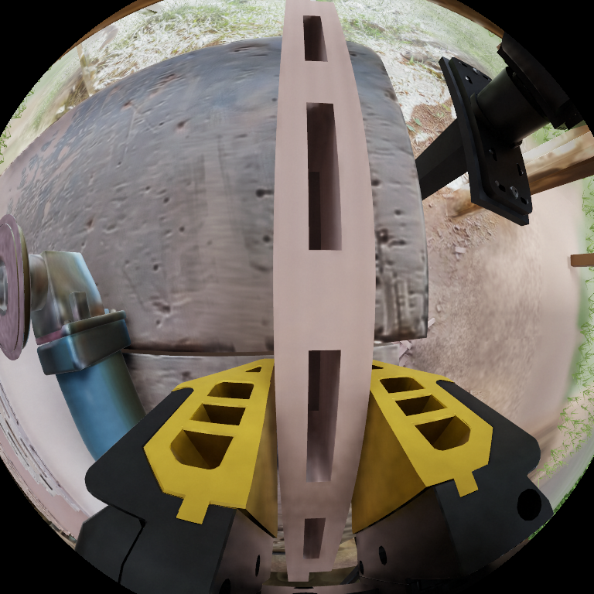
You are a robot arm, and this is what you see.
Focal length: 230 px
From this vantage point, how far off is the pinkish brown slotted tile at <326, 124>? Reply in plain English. Its depth is about 0.059 m.
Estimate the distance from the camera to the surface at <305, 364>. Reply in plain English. The camera is 0.052 m from the surface at <305, 364>.
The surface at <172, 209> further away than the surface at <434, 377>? yes
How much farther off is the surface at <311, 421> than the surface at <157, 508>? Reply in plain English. That's about 0.072 m.
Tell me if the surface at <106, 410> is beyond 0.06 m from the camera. yes
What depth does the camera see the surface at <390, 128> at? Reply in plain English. About 0.142 m.
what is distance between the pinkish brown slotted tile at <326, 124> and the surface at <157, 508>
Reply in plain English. Around 0.095 m.
